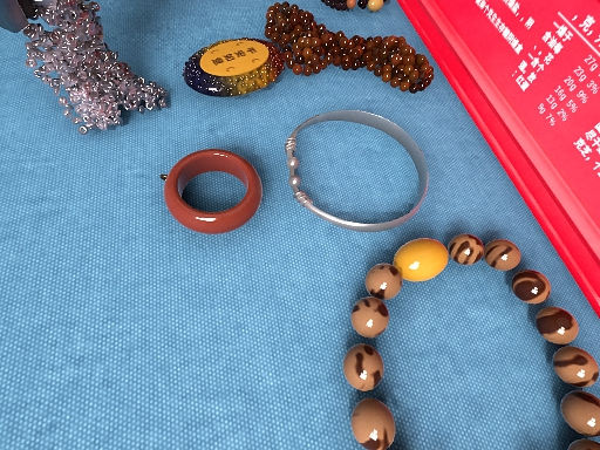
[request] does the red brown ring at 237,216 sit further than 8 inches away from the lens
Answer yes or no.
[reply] No
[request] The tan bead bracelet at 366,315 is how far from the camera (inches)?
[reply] Approximately 3.3 inches.
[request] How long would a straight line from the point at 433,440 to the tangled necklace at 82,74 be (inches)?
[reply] I get 5.5 inches.
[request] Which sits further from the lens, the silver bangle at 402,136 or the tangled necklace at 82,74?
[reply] The silver bangle is further away.
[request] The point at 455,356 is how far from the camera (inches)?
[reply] It's 3.6 inches away.
